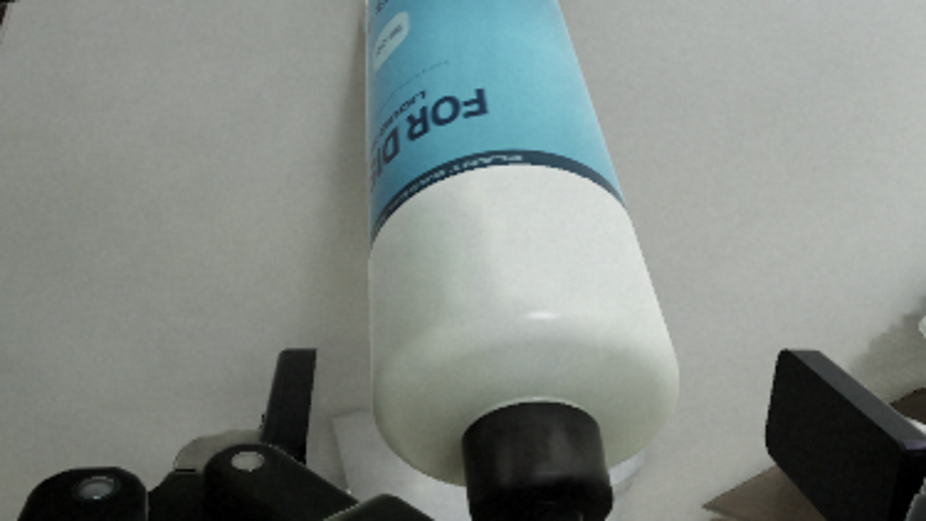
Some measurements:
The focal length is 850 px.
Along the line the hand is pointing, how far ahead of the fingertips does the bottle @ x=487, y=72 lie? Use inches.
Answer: 1.8 in ahead.
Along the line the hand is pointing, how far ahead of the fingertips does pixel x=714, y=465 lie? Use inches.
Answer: 11.8 in ahead.
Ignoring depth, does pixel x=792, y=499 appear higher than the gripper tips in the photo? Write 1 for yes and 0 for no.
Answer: 0.
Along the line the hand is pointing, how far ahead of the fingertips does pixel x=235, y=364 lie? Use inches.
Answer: 9.9 in ahead.
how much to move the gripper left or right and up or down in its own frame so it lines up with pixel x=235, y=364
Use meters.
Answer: Go 0.099 m left and 0.114 m down.
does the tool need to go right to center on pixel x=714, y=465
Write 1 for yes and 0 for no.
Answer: 1
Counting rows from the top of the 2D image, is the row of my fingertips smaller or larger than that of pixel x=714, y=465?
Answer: The row number is smaller for the fingertips.
